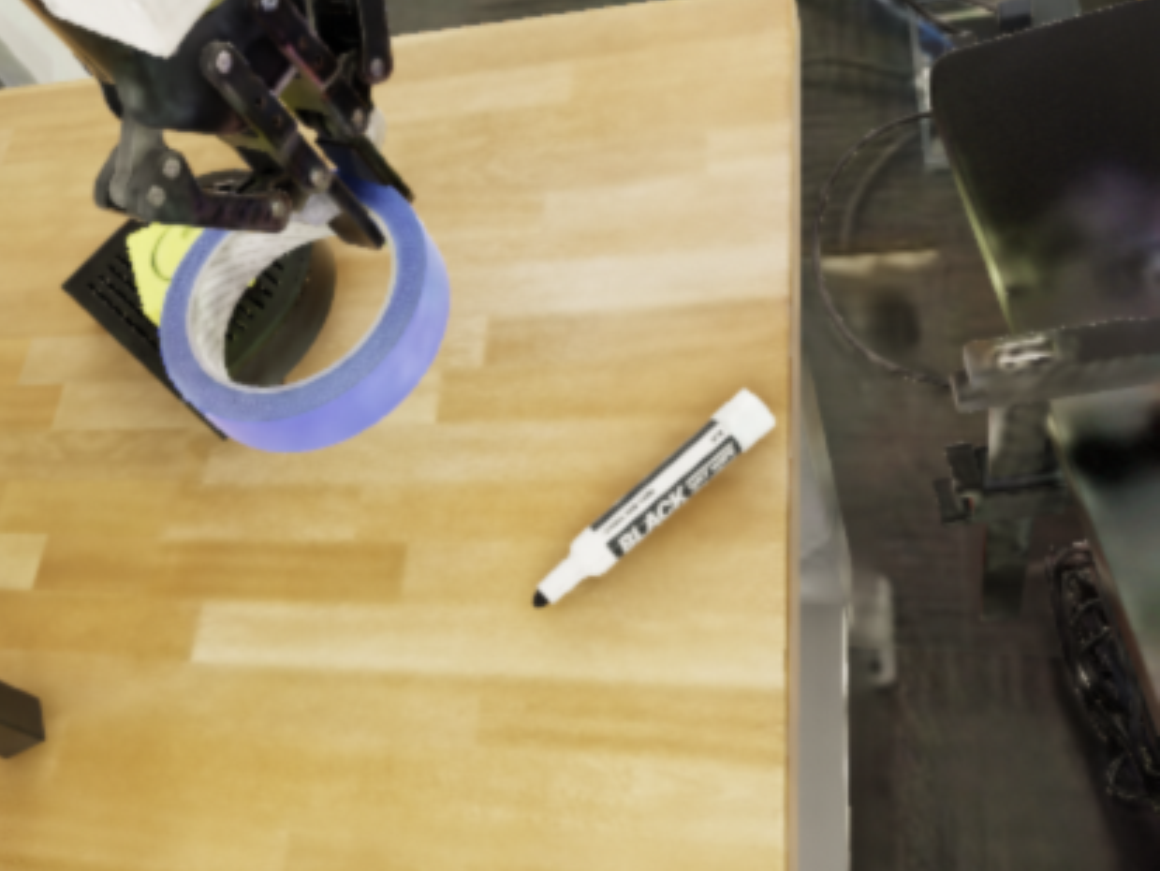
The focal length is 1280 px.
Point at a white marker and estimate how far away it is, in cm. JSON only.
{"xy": [647, 495], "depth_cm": 48.8}
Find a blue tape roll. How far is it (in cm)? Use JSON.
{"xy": [330, 411], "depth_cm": 42.6}
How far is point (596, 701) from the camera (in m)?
0.47
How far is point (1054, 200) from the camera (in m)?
0.49
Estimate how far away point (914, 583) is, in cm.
117.6
